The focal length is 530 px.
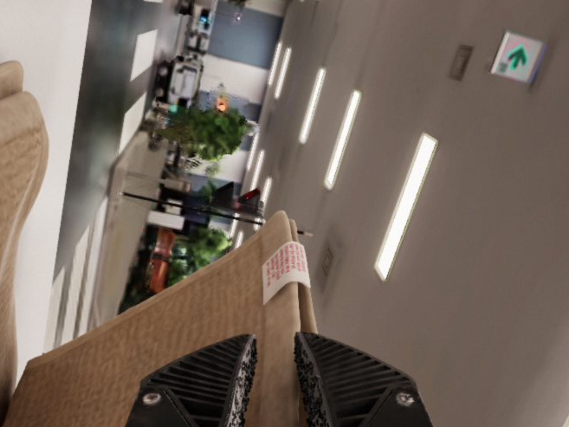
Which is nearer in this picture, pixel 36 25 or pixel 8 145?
pixel 8 145

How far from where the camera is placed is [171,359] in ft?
0.82

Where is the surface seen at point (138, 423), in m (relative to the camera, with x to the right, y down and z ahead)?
(-0.036, 0.052, 0.130)

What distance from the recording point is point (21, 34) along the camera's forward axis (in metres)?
0.26

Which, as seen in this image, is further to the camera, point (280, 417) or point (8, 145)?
point (8, 145)

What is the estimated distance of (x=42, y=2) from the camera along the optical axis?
27.5cm

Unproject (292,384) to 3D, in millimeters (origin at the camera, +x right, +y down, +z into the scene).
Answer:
(3, 58, 180)

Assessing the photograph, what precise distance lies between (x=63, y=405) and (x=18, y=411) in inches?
1.60

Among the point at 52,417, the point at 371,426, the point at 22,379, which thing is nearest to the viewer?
the point at 371,426

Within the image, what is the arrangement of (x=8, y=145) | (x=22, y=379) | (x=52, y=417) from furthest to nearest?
(x=22, y=379) → (x=52, y=417) → (x=8, y=145)

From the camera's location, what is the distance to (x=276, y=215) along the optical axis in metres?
0.28

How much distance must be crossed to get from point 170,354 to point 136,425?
0.420 feet

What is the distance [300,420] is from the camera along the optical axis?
0.638 feet

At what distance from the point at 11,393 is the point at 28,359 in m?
0.08

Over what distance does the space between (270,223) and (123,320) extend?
0.11 metres

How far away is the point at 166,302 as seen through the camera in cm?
29.2

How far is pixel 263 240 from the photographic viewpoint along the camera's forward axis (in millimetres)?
270

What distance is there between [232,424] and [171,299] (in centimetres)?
16.2

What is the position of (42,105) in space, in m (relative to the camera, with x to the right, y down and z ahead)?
(-0.146, -0.065, 0.313)

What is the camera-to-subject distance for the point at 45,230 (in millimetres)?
385

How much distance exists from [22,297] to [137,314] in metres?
0.12

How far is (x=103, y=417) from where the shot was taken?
254 millimetres
